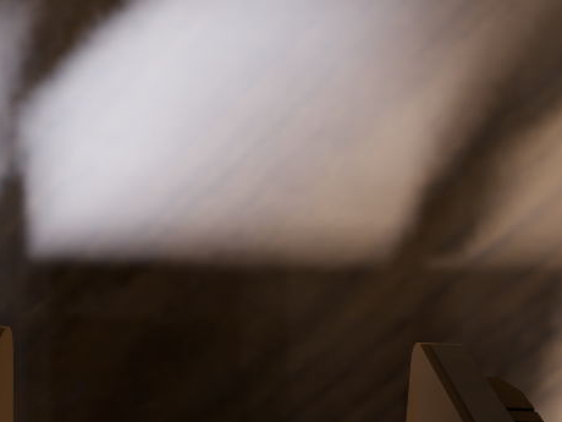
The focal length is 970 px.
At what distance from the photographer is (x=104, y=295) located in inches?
6.86

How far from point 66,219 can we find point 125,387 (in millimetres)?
40

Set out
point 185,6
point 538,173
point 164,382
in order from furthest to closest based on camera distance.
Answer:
point 164,382 → point 538,173 → point 185,6

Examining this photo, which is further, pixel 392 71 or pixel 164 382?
pixel 164 382

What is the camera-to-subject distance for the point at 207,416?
19.3 centimetres

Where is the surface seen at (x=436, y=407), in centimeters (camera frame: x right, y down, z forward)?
(2.1, 2.7, 13.8)

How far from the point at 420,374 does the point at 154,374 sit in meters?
0.06

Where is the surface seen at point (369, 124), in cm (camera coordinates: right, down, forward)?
(1.4, -1.4, 15.8)

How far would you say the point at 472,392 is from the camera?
13.3 centimetres

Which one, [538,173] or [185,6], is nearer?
[185,6]

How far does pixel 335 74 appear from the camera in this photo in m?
0.15

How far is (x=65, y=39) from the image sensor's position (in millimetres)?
146

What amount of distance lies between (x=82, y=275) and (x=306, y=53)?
0.06 metres

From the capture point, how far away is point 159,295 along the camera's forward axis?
0.17 m

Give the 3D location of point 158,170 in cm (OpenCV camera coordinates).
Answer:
(-2.0, -0.7, 16.0)

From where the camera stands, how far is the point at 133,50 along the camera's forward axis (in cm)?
14.8

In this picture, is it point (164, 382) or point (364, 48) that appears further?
point (164, 382)

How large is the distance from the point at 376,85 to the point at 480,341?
5.9cm

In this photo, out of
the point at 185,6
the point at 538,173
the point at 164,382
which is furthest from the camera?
the point at 164,382

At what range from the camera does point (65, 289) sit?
0.17 metres

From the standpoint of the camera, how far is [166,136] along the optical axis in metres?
0.16

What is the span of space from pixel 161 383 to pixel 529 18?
95 millimetres
